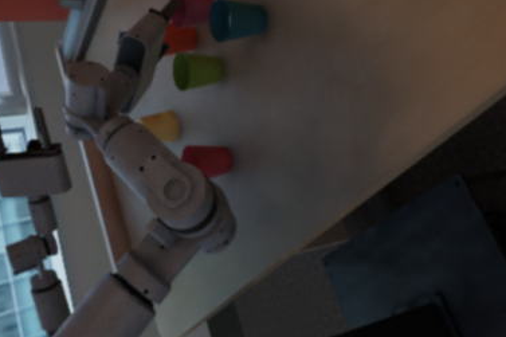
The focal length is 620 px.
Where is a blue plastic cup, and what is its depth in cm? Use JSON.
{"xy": [242, 24], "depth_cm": 104.5}
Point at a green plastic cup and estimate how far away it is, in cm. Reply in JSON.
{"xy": [201, 67], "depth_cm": 119.0}
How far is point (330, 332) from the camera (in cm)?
218.5
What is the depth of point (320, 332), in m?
2.240
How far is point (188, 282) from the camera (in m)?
1.446
